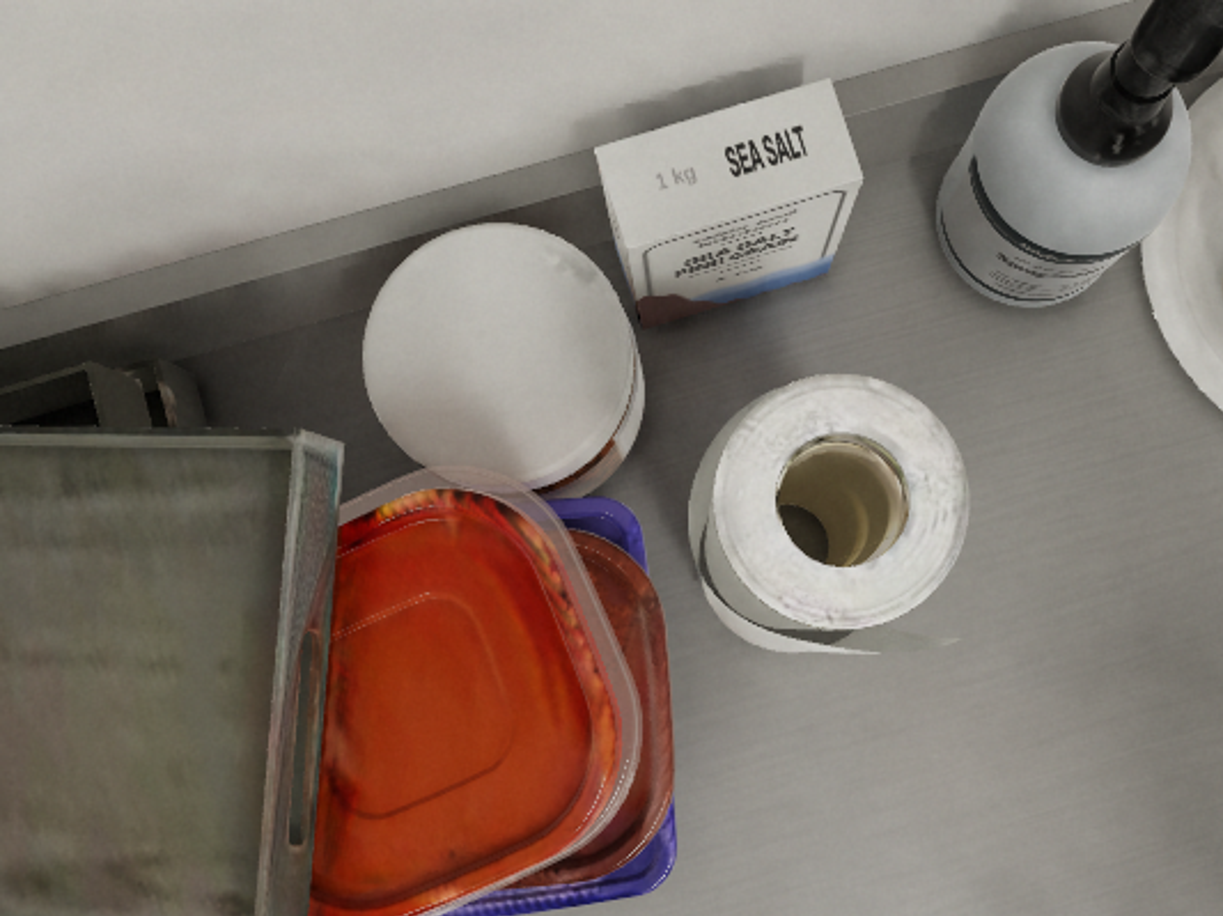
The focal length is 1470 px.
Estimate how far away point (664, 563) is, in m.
0.751
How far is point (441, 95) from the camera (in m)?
0.566
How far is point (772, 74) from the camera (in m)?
0.648
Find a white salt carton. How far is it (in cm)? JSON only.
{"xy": [682, 196], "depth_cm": 60.1}
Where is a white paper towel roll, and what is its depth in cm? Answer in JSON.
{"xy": [912, 513], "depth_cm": 48.0}
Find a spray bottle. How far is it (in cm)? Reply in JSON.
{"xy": [1022, 242], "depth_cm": 66.4}
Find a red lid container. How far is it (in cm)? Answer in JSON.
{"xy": [627, 772], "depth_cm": 54.5}
